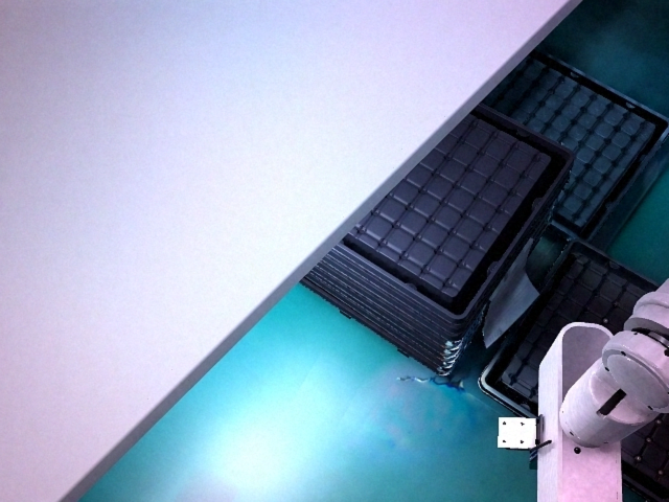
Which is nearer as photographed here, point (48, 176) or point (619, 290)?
point (48, 176)

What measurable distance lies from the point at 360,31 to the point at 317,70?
0.118ft

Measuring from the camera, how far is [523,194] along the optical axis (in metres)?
0.726

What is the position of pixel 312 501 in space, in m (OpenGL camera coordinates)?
(-0.025, -0.274, -0.807)

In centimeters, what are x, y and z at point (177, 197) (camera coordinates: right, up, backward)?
(-8.1, 2.8, -37.9)

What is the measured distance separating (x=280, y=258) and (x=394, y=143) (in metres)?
0.087

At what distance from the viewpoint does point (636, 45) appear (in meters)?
1.051

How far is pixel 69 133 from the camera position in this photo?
15.72 inches

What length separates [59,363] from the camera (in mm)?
344

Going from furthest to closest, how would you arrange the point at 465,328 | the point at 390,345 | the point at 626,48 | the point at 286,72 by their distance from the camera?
the point at 626,48
the point at 390,345
the point at 465,328
the point at 286,72

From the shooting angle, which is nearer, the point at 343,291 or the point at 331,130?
the point at 331,130

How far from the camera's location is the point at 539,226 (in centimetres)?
79.8

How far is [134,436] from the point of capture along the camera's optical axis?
0.335 m

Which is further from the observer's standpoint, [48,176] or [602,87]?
[602,87]

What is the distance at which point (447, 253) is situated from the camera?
2.305 feet

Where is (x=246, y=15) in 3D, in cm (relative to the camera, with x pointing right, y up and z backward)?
(-5.1, 13.7, -42.9)

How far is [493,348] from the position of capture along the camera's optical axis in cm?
87.0

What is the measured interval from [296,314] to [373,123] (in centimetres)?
53.3

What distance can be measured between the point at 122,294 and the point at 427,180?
0.438 m

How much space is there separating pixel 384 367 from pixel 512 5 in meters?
0.526

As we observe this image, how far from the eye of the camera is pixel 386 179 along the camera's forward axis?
14.88 inches

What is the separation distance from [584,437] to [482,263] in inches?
8.10

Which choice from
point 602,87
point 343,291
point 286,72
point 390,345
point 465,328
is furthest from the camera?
point 602,87
